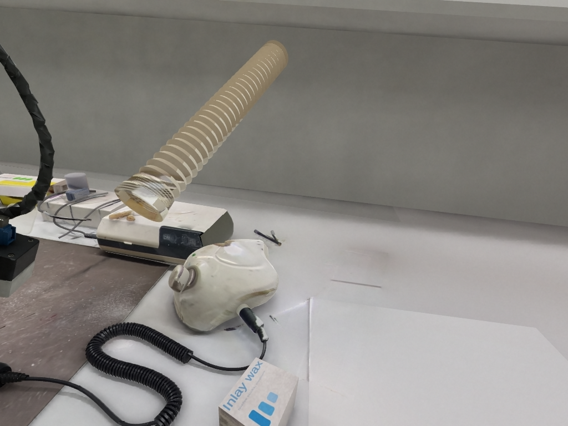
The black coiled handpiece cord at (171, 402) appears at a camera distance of 251mm.
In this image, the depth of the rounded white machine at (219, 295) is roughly 341mm.
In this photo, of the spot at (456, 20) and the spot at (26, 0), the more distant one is the spot at (26, 0).
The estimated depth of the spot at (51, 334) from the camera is 319mm.
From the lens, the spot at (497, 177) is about 743mm away.
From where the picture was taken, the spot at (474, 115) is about 686mm away.
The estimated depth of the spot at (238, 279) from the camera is 356mm.
